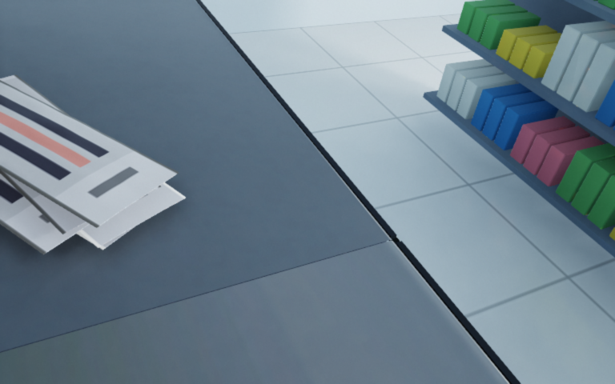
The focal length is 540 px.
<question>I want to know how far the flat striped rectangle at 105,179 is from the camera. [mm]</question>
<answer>317</answer>
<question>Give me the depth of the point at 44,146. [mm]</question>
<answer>332</answer>
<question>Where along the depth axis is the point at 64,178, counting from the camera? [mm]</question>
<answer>313</answer>
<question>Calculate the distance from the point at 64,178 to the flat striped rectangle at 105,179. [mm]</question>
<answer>23</answer>
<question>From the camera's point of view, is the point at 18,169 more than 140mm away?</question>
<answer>Yes</answer>
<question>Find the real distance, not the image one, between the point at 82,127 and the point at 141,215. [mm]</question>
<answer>80</answer>
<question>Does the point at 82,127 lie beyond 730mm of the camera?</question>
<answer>No</answer>
